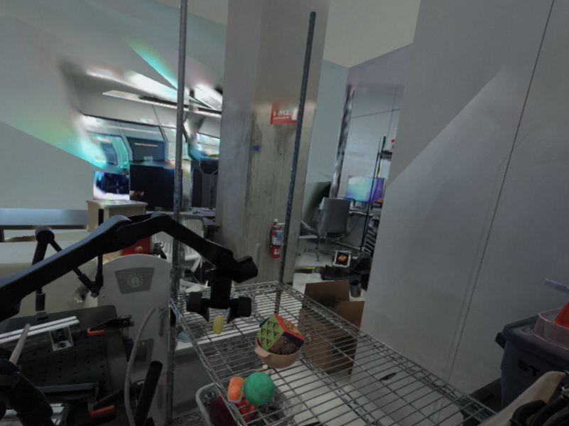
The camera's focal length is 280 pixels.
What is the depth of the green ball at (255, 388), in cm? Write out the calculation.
Actual size ≈ 6.4 cm
Edges: (243, 388), (273, 388)
Apparent size = 273 - 243 = 30 px
Depth = focal length * actual size / apparent size = 280 * 6.4 / 30 = 59.7 cm
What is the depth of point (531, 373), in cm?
67.7
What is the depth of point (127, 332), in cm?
74.8
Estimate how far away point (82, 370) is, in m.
0.583
